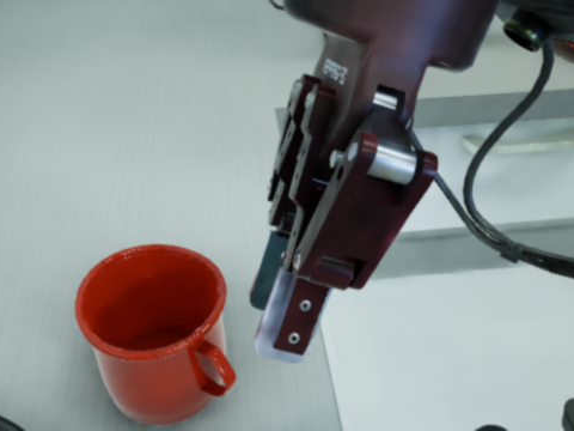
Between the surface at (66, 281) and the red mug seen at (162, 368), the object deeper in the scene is the surface at (66, 281).
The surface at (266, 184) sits 58.6 centimeters from the camera.
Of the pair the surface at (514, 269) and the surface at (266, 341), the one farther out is the surface at (514, 269).
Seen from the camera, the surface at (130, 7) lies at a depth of 92.4 centimeters.
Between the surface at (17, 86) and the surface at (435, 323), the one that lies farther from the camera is the surface at (435, 323).
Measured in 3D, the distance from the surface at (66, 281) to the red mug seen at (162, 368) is 17.7 centimeters.
